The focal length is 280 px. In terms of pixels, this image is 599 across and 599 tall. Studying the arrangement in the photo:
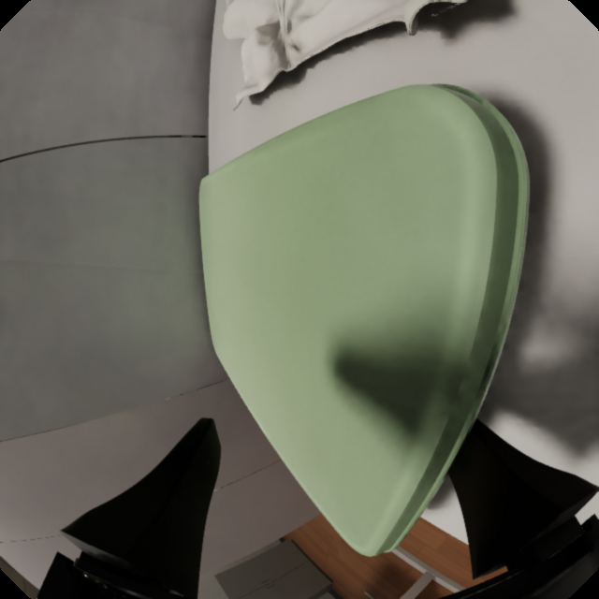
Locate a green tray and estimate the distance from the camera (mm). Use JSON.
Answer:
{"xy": [372, 285], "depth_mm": 93}

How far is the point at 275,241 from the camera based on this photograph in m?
0.15

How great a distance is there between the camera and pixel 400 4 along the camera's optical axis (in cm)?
8.0

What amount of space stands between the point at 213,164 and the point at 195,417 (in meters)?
0.42

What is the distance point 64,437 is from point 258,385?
14.99 inches

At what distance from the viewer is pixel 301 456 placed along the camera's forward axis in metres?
0.18

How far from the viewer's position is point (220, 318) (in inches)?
12.66

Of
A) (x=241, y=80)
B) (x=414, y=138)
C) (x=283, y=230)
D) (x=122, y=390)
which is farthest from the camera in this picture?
(x=122, y=390)

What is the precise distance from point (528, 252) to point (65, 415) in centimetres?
53.5

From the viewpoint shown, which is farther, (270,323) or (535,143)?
(270,323)

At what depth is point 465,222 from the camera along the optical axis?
0.06 meters

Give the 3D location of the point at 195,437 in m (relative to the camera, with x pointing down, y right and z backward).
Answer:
(0.048, -0.036, -0.084)

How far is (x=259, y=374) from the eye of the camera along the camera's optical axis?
0.734ft

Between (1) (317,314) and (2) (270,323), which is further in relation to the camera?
(2) (270,323)

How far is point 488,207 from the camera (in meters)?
0.05

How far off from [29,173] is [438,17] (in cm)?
44.5

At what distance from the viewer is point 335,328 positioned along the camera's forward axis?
117 millimetres

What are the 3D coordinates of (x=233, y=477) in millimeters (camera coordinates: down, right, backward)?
(473, -175, -617)
